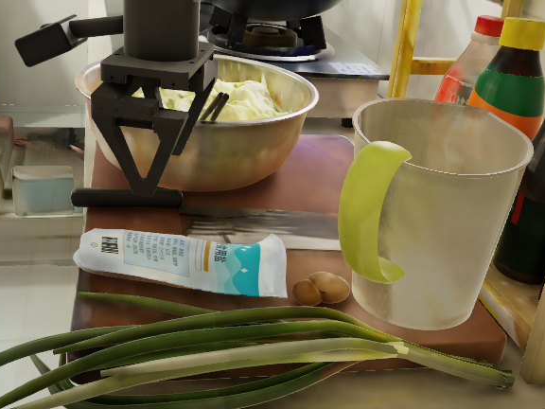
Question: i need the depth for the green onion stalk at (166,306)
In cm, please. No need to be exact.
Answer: The green onion stalk at (166,306) lies at roughly 58 centimeters from the camera.

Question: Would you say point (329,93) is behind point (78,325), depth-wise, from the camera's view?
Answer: yes

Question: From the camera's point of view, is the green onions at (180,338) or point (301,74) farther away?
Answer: Between point (301,74) and the green onions at (180,338), the one lying at greater depth is point (301,74).

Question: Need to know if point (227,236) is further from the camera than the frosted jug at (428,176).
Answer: yes

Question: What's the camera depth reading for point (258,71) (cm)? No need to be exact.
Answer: The estimated depth of point (258,71) from the camera is 95 centimeters.

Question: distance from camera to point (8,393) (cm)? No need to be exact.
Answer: The distance from the camera to point (8,393) is 50 centimeters.

